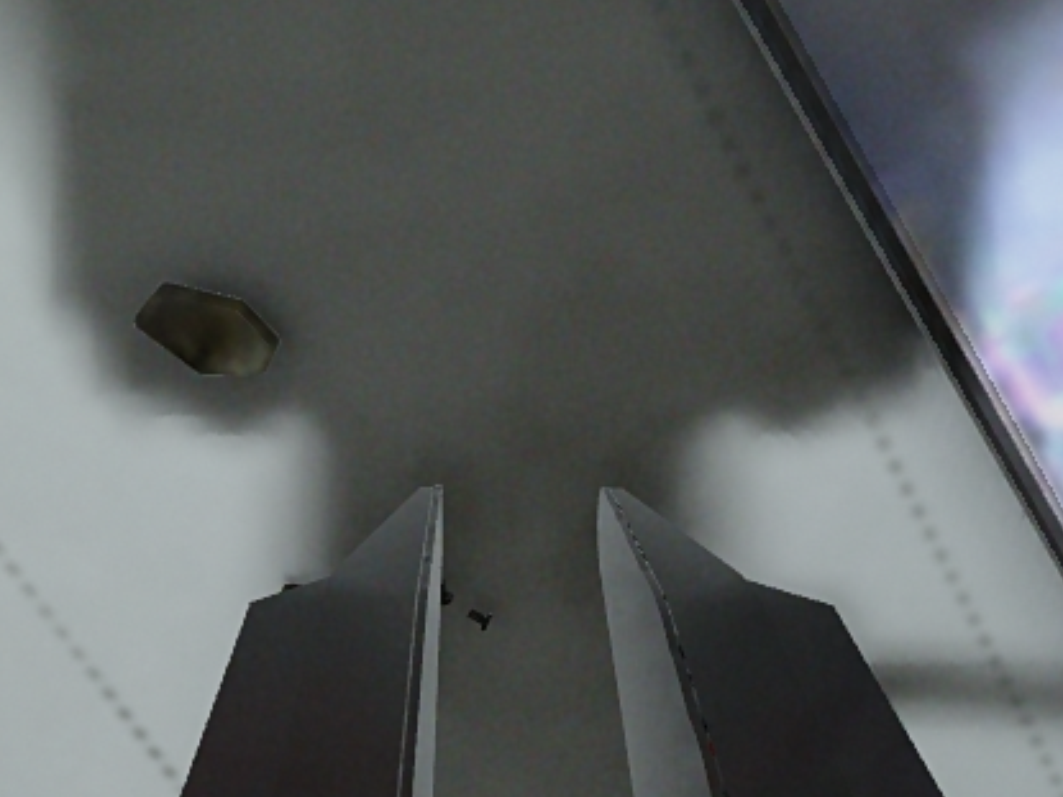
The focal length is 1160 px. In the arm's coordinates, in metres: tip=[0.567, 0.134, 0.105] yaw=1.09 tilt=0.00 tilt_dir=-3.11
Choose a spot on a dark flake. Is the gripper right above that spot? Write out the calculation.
Dark flake: pixel (193, 313)
Going straight down, the gripper lands at: (513, 435)
Gap right in the image ≈ -0.035 m
Gap up in the image ≈ 0.015 m
Image right, in the arm's axes = (cos(yaw), sin(yaw)) = (cos(1.09), sin(1.09)) = (0.462, 0.887)
Image up, in the arm's axes = (-sin(yaw), cos(yaw)) = (-0.887, 0.462)
Move = gap right × image right + gap up × image up = -0.035 × (0.462, 0.887) + 0.015 × (-0.887, 0.462) = (-0.029, -0.024) m
Goal = tip + move = (0.567, 0.134) + (-0.029, -0.024) = (0.538, 0.110) m
Distance to move = √((-0.029)² + (-0.024)²) = 0.038 m
Lined up (within 0.02 m)? 0.038 ≥ 0.02, so no
